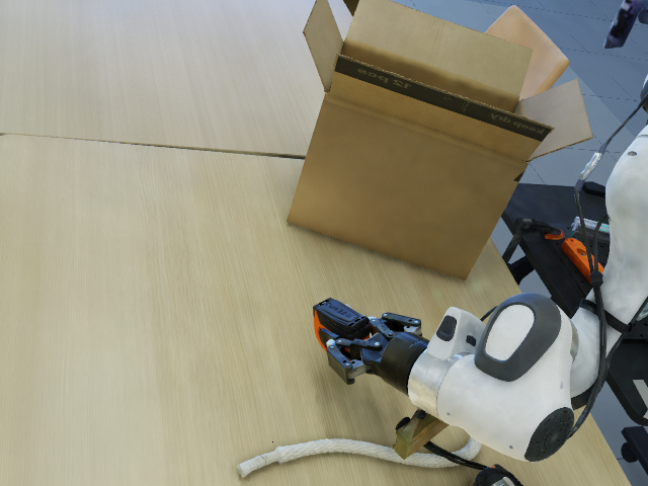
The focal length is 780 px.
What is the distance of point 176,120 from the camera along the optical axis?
1.507 metres

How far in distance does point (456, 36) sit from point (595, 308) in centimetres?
63.1

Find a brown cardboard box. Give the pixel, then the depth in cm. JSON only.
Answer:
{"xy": [397, 80], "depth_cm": 111.1}

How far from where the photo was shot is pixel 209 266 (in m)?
1.223

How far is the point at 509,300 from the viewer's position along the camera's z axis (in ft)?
2.901

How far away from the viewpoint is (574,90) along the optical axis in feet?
4.230

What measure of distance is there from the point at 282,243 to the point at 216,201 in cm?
14.4

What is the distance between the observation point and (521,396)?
32.60 inches

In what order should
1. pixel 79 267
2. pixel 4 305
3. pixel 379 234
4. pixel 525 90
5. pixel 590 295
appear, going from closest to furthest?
pixel 590 295, pixel 4 305, pixel 79 267, pixel 379 234, pixel 525 90

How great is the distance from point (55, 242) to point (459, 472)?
67.8 cm

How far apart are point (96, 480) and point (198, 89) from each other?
93.2 centimetres

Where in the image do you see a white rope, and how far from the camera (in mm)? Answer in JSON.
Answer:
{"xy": [288, 450], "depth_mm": 981}

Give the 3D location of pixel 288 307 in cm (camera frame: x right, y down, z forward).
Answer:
(-5.6, 10.0, 120.1)

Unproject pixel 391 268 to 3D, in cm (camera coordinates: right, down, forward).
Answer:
(11.6, 4.5, 134.0)

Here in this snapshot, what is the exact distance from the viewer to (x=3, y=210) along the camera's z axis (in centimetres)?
119.7

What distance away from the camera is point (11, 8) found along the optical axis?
5.447 ft

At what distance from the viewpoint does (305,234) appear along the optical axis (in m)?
1.349

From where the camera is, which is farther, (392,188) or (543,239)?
(543,239)

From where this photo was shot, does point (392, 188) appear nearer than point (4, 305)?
No
